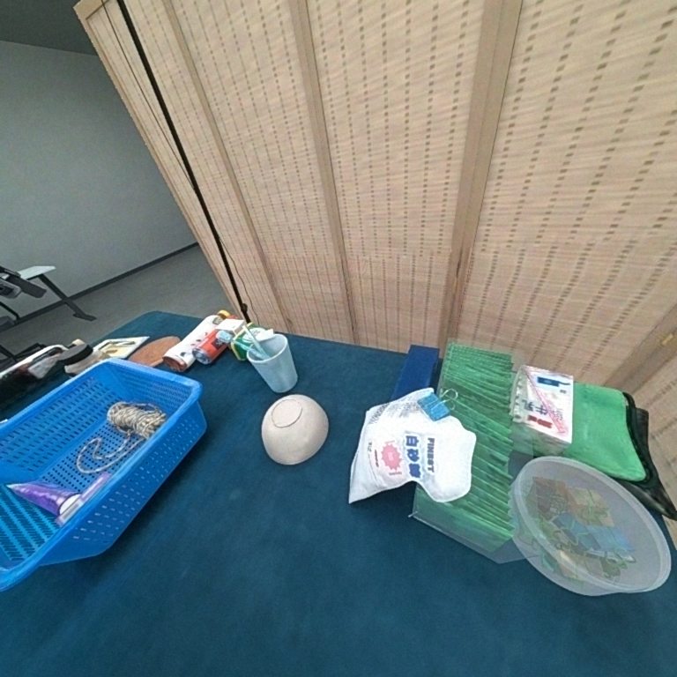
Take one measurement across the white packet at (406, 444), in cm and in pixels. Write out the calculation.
Real size ~ 13.7 cm
Edges: (358, 445), (475, 444)
Size in the image = sqrt((475 - 358)**2 + (445 - 444)**2) = 117 px
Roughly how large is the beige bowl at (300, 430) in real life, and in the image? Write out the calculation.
Real size ~ 10.5 cm
Edges: (270, 406), (315, 452)
Size in the image = sqrt((315 - 270)**2 + (452 - 406)**2) = 64 px
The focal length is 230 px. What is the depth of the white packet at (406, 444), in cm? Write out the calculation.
Depth = focal length * real size / size in the image = 230 * 13.7 / 117 = 26.9 cm
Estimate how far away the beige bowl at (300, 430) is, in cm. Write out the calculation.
Depth = focal length * real size / size in the image = 230 * 10.5 / 64 = 37.7 cm
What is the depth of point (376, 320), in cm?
116.6
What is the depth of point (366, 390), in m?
0.445
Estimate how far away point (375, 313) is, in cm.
114.2
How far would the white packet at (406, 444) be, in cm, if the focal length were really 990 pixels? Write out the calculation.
Depth = focal length * real size / size in the image = 990 * 13.7 / 117 = 115.9 cm
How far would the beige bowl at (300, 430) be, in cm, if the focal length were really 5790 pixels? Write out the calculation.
Depth = focal length * real size / size in the image = 5790 * 10.5 / 64 = 949.9 cm
